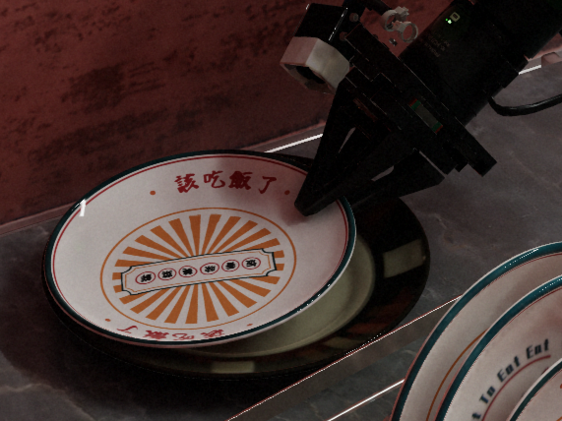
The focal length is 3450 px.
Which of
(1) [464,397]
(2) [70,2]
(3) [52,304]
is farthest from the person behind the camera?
(2) [70,2]

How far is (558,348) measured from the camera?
1.69 meters

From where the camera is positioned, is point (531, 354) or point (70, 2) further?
point (70, 2)

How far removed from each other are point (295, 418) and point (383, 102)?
0.619ft

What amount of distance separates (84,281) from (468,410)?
1.244ft

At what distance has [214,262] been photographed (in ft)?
6.50

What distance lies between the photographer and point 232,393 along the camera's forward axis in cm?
193.1

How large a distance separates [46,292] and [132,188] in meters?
0.10

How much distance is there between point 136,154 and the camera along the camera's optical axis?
2.19 meters

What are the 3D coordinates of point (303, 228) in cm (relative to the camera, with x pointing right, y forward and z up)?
(1.3, 199.5, -1.1)

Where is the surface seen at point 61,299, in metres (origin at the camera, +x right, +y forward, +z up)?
(-0.124, 1.951, -0.050)

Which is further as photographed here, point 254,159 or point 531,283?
point 254,159

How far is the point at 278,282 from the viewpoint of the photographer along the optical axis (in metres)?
1.96

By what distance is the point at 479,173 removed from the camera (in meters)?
2.01

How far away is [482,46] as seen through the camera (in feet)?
6.48

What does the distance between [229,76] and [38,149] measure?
0.440 ft

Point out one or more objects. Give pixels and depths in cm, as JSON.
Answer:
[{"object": "white plate", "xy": [211, 225], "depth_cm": 201.1}, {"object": "wire dish rack", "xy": [376, 349], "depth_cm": 178.2}]

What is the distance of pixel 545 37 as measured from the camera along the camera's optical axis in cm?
198.8
